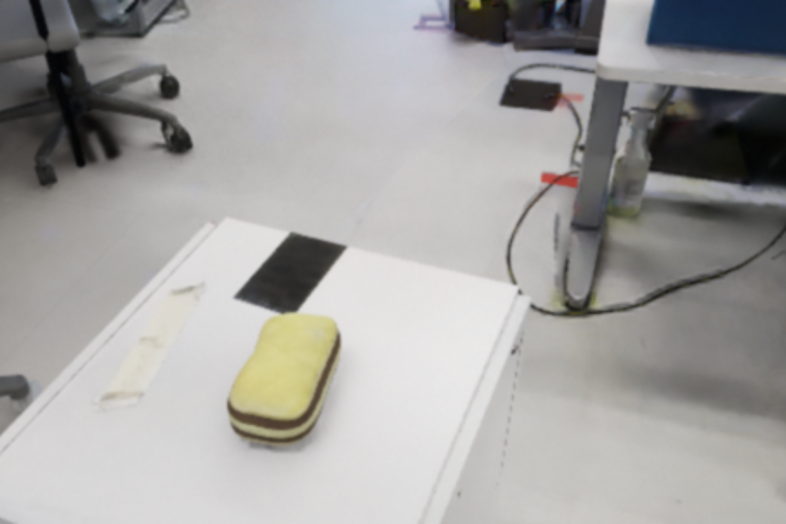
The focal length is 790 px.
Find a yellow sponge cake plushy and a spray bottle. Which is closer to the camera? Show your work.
Yellow sponge cake plushy: pixel (292, 396), depth ≈ 42.3 cm
Spray bottle: pixel (623, 174), depth ≈ 194.1 cm
Comparison: 42.3 < 194.1
Closer: yellow sponge cake plushy
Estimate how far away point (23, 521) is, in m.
0.366
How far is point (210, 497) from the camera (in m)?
0.427
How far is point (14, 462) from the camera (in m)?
0.456
